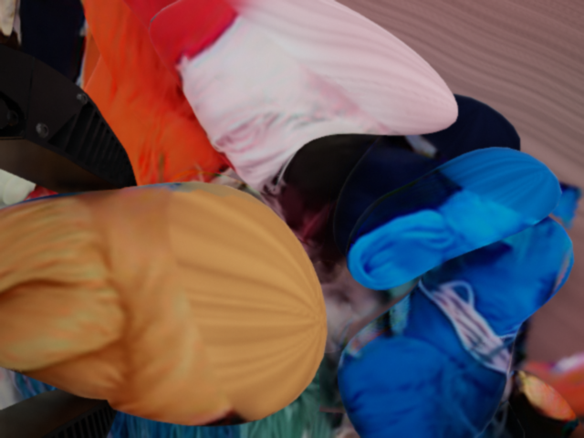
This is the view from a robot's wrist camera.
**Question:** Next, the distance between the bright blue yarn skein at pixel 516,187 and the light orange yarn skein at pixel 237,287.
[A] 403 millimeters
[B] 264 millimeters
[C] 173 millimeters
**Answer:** C

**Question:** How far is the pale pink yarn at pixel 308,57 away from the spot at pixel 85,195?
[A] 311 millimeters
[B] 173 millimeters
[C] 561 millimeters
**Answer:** B

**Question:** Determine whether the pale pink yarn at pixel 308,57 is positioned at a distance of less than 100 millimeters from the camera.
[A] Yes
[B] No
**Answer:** B

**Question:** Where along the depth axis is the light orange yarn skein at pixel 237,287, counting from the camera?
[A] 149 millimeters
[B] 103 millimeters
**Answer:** A

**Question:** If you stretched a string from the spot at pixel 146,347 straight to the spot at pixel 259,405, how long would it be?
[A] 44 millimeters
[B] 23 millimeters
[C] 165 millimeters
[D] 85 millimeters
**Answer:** A

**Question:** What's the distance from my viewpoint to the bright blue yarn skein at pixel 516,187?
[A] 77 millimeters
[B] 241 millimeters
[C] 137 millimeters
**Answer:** B

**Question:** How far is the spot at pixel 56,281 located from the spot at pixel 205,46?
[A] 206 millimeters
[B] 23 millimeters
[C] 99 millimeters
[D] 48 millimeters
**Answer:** A

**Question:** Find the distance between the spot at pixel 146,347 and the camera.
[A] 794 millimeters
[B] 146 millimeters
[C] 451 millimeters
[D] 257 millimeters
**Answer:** B

